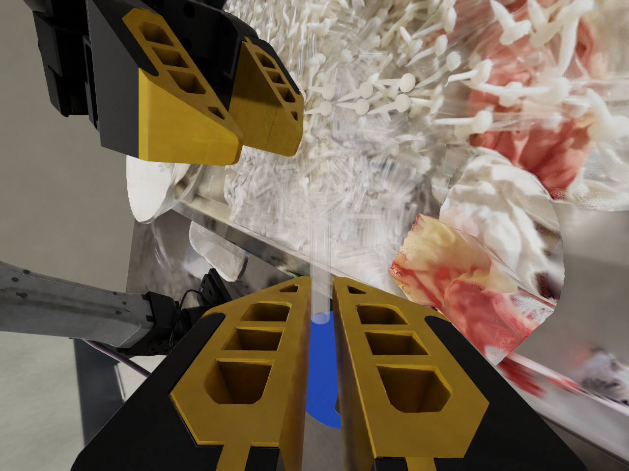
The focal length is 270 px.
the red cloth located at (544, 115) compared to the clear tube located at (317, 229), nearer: clear tube
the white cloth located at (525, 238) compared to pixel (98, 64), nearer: pixel (98, 64)
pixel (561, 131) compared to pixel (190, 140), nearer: pixel (190, 140)
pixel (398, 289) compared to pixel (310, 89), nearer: pixel (398, 289)
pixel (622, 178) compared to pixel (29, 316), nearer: pixel (622, 178)
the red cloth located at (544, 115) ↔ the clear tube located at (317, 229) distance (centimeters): 21.4
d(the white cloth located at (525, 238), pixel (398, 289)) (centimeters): 11.4
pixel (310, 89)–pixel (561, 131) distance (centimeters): 25.5
